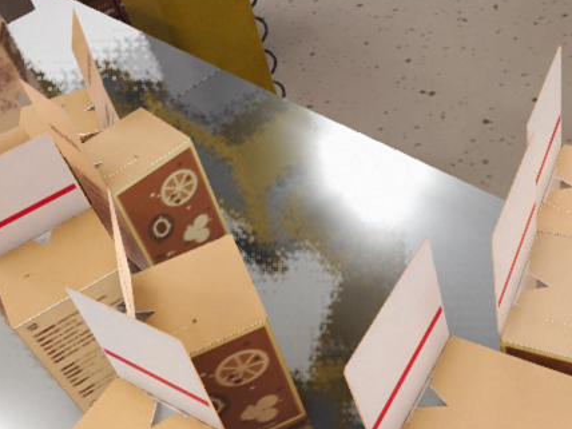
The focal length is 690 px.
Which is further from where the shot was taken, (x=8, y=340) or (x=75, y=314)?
(x=8, y=340)

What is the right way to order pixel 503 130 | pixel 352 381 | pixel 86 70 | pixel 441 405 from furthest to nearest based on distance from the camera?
pixel 503 130 → pixel 86 70 → pixel 441 405 → pixel 352 381

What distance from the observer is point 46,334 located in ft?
1.369

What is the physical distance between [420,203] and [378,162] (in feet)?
0.217

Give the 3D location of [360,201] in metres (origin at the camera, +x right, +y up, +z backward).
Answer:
(0.061, 0.011, -0.567)

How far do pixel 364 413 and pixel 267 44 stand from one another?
215.2cm

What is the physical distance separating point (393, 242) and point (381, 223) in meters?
0.023

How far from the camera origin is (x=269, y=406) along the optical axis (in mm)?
412

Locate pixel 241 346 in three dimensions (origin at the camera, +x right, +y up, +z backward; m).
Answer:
(-0.024, -0.071, -0.371)

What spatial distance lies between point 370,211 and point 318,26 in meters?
1.890

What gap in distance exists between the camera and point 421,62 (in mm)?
2040

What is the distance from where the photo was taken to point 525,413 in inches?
11.51

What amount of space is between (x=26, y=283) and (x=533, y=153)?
303 millimetres

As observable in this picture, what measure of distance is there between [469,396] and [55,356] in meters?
0.255

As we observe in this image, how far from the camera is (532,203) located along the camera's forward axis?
13.44 inches

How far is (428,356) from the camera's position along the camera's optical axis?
0.313 meters

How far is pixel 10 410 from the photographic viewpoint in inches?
19.52

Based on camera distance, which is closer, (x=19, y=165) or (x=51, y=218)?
(x=19, y=165)

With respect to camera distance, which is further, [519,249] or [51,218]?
[51,218]

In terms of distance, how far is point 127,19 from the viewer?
6.634ft

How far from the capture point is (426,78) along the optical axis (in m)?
1.975

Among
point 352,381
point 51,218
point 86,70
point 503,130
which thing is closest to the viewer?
point 352,381

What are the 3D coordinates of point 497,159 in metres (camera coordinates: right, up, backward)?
(0.515, 0.133, -1.661)
